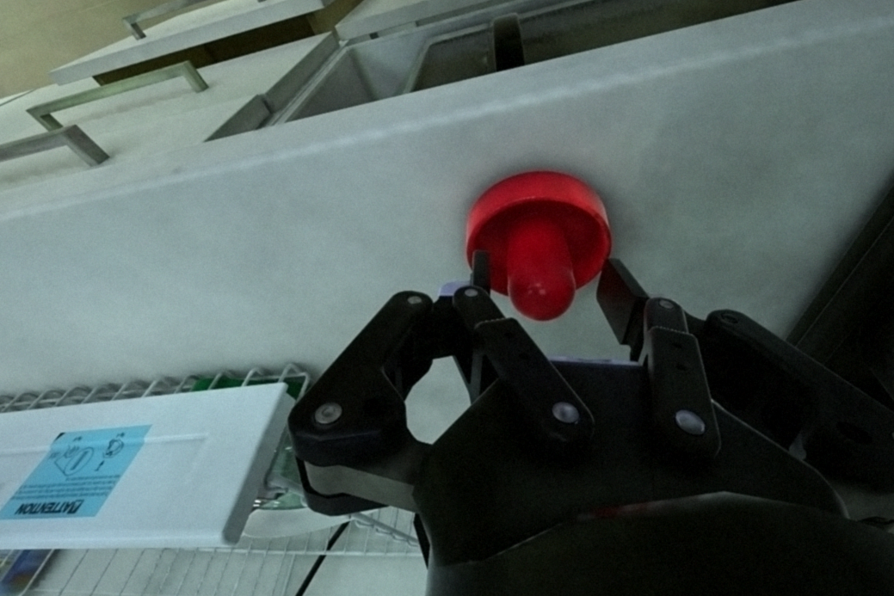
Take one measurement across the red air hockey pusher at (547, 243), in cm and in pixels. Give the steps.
True span ≈ 7.6 cm
Endpoints: (486, 190), (590, 281)
Span in pixels = √((590 - 486)² + (281 - 190)²) = 138 px
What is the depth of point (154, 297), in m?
0.260
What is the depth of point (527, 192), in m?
0.164
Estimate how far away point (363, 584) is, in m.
0.568
